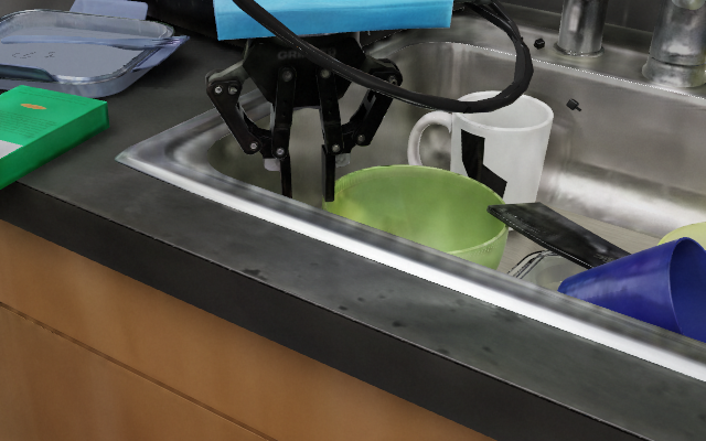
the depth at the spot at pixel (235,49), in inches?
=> 35.3 inches
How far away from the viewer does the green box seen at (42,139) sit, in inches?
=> 25.9 inches
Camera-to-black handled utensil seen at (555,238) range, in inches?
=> 27.2 inches
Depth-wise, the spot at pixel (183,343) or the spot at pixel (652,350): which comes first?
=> The spot at pixel (652,350)
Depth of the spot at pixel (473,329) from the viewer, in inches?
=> 20.1 inches
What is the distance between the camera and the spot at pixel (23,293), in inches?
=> 29.6 inches
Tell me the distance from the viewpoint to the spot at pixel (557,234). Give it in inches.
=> 27.4 inches
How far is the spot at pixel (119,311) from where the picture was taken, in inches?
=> 27.1 inches
